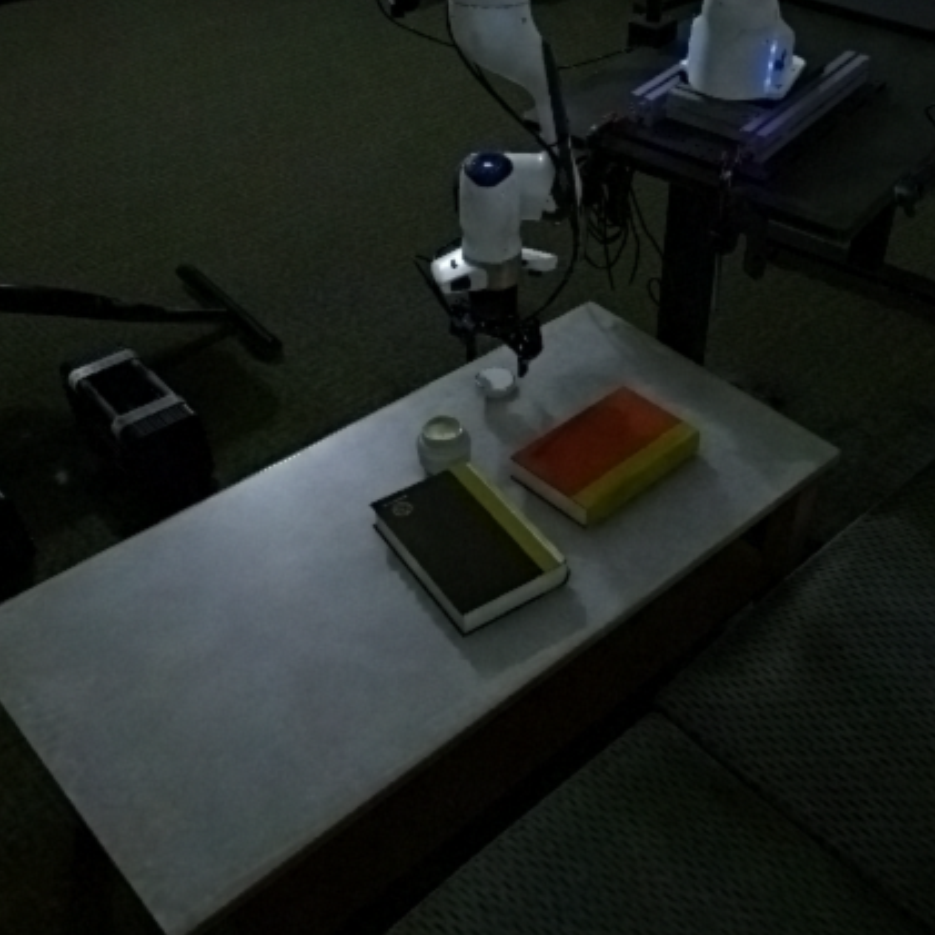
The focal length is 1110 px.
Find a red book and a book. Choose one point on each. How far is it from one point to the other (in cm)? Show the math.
Red book: pixel (589, 463), depth ≈ 158.4 cm
Book: pixel (480, 587), depth ≈ 140.2 cm
Gap across the image ≈ 21.1 cm
Depth gap = 158.4 − 140.2 = 18.2 cm
Total distance = √(gap across the image² + depth gap²) = √(21.1² + 18.2²) = 27.9 cm
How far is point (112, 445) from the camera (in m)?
2.170
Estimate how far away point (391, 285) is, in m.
2.790
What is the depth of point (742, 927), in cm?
120.9
